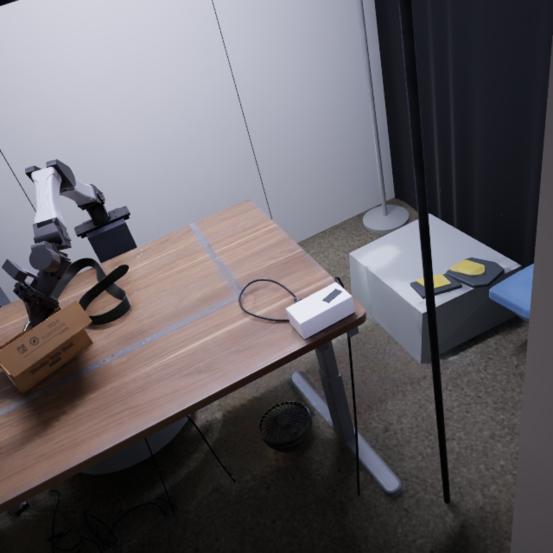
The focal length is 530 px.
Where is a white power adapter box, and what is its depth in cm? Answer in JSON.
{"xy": [314, 319], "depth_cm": 118.9}
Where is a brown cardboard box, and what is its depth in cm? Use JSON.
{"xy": [36, 348], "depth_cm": 114.8}
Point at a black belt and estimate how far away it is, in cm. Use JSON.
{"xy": [108, 280], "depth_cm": 154.0}
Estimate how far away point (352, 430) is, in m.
1.906
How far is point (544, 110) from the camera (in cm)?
192.0
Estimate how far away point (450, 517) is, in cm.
167.2
